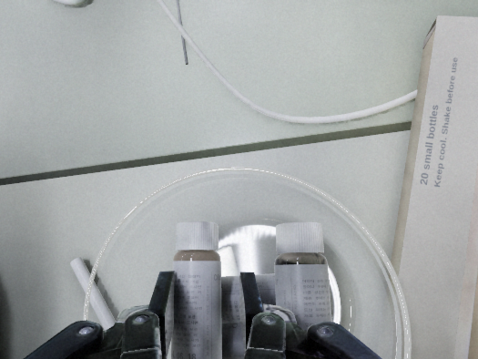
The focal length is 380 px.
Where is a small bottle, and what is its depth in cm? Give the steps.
Pixel: (205, 337)
Edge pixels: (174, 292), (221, 292)
Apparent span = 221 - 174 = 47 px
True span ~ 2.2 cm
Distance from the camera = focal length * true span / apparent span = 380 * 2.2 / 47 = 17.8 cm
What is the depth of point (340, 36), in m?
0.232
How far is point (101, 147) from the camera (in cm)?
25.9
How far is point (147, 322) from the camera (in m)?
0.136
